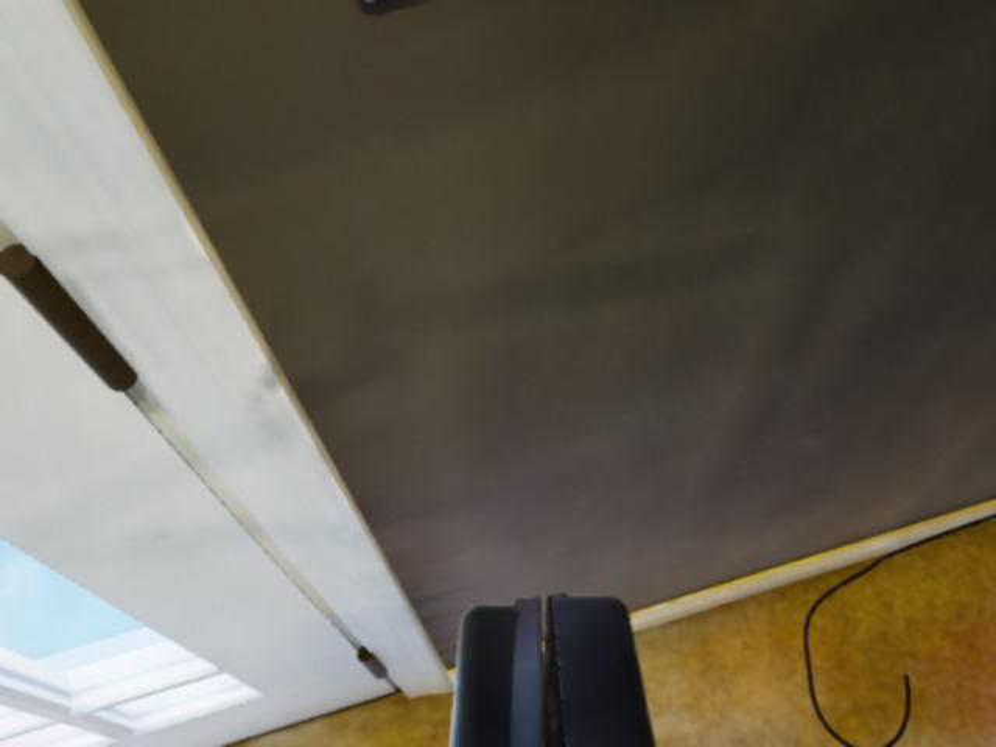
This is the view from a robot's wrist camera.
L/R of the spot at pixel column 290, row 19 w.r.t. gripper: Left
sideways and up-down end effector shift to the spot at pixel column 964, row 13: Right: 18.2 centimeters, then up: 2.7 centimeters
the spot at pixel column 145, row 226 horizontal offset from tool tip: Left: 12.8 centimeters
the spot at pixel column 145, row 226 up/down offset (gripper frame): Down: 3.8 centimeters
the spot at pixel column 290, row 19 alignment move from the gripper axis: Left: 6.8 centimeters, then up: 3.4 centimeters
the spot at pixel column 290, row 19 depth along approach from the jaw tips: 27.3 centimeters
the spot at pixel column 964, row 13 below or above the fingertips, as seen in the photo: Above
